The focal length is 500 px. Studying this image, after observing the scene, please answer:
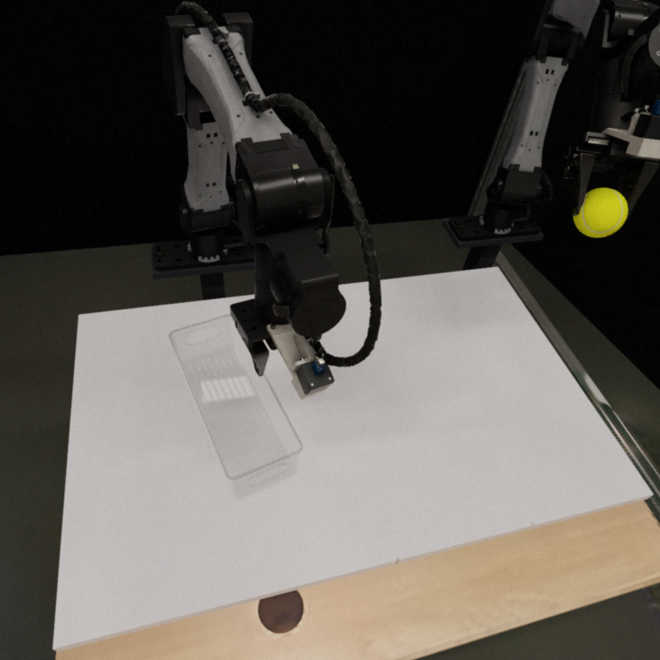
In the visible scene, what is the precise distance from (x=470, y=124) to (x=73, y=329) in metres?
1.643

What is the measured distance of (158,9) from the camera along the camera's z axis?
4.679 feet

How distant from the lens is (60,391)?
1.508m

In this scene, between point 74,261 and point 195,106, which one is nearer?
point 195,106

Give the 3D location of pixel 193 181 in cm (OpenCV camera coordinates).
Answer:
(-21.0, -22.7, 77.1)

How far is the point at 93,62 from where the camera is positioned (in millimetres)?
1476

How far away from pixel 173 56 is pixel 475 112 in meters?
1.647

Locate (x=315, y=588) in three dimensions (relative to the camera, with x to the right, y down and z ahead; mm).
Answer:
(-18, 322, 611)

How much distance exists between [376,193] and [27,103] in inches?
49.11

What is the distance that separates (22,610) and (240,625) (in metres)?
0.860

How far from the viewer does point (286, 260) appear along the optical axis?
463 mm

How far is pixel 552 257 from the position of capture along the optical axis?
6.610ft

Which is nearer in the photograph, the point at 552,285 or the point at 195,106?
the point at 195,106

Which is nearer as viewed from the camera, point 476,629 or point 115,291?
point 476,629

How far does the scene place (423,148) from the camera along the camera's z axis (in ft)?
6.486

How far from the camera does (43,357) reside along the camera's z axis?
1.584m

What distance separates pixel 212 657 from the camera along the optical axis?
21.81 inches
